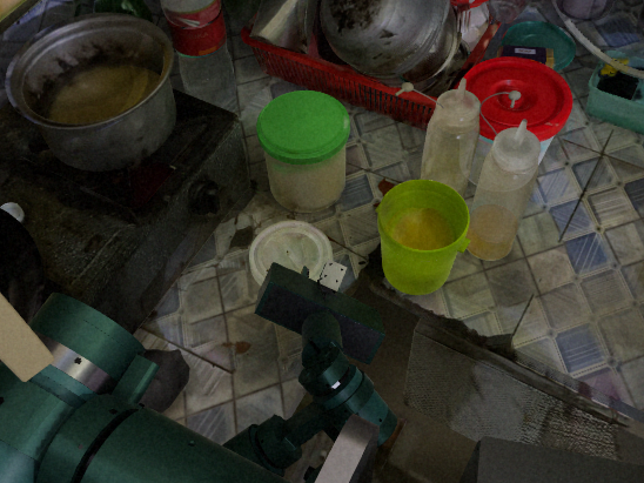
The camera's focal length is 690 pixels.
(1) Depth estimate for the beige flat board at <13, 341>, please.
Solution: About 34.0 cm.
(2) Would you say the translucent squeeze bottle at <502, 214> is behind the metal cup at <279, 24>, depth-wise, from the camera's view?
Solution: No.
(3) I want to know how far the dirty steel pot at <401, 11> is from the camera.
Solution: About 100.2 cm.
(4) Pixel <608, 88> and the lime green container at <423, 263>: which of them is farther from the lens?
Solution: Pixel <608, 88>.
(5) Say how far the lime green container at <423, 263> is from the beige flat board at <13, 341>.
Solution: About 65.4 cm.
